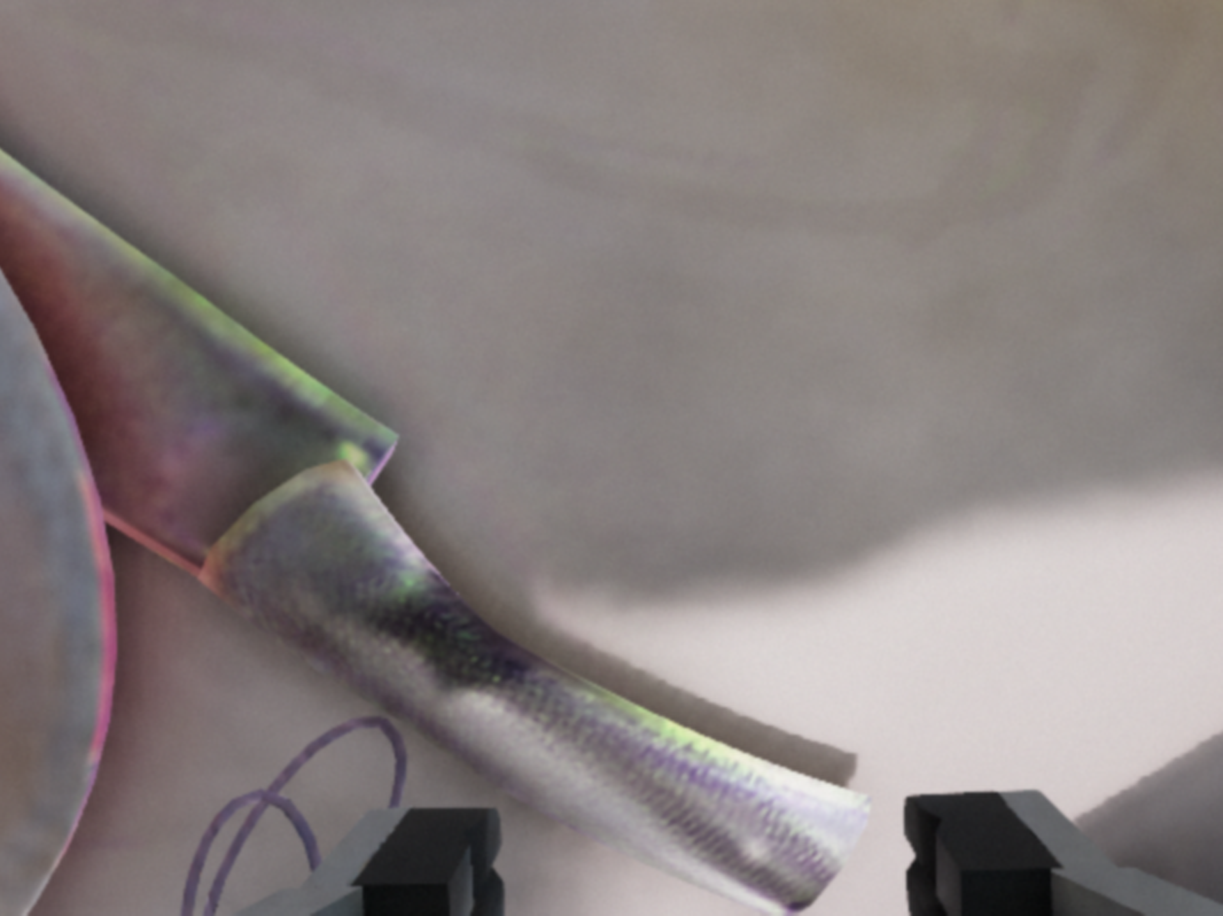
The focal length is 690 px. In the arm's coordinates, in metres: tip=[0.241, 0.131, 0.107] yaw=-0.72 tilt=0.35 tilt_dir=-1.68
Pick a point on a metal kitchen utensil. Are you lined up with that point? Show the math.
Metal kitchen utensil: at (322, 568)
Going straight down, the gripper lands at: (645, 652)
Error right in the image ≈ -0.046 m
Error up in the image ≈ 0.029 m
Image right, in the arm's axes = (cos(yaw), sin(yaw)) = (cos(-0.72), sin(-0.72)) = (0.752, -0.659)
Image up, in the arm's axes = (-sin(yaw), cos(yaw)) = (0.659, 0.752)
Move = error right × image right + error up × image up = -0.046 × (0.752, -0.659) + 0.029 × (0.659, 0.752) = (-0.015, 0.052) m
Target = tip + move = (0.241, 0.131) + (-0.015, 0.052) = (0.226, 0.183) m
Length of the move = √((-0.015)² + 0.052²) = 0.054 m
Lined up (within 0.02 m)? 0.054 ≥ 0.02, so no
